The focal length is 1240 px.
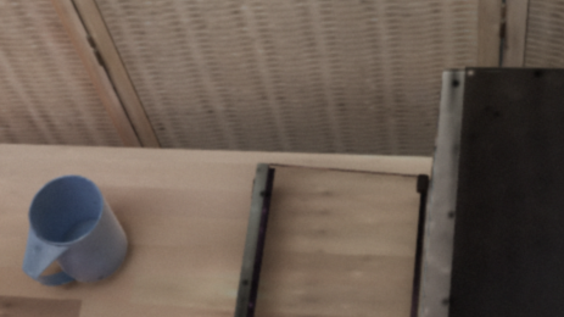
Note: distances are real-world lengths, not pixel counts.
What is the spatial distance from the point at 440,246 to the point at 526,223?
7.1cm

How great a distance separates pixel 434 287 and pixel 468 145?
0.425 feet

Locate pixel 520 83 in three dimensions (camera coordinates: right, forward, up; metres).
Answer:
(0.203, 1.082, 0.064)

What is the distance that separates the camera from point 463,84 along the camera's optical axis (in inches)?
43.08

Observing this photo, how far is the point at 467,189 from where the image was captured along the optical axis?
3.424 ft

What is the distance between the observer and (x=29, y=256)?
123.1 cm

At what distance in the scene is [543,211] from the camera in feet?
3.36

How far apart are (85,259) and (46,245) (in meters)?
0.05

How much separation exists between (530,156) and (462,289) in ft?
0.43

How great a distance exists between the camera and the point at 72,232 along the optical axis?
1334 mm

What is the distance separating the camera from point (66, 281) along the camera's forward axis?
1.29 metres

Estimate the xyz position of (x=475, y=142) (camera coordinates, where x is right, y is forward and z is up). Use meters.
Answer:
(0.162, 1.063, 0.014)

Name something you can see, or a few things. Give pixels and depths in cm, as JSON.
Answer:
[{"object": "blue cup", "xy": [77, 222], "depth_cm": 133.2}]

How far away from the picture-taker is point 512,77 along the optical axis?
1086mm

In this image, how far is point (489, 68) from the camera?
1095 millimetres
